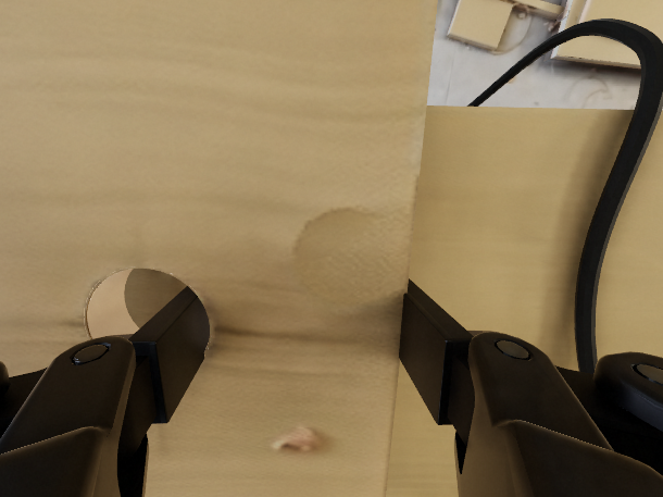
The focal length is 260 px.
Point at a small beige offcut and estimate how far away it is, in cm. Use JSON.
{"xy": [474, 27], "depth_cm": 79.2}
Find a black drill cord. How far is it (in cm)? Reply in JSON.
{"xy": [643, 131], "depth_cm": 10.6}
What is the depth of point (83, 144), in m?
0.07
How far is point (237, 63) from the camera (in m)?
0.06
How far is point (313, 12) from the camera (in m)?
0.06
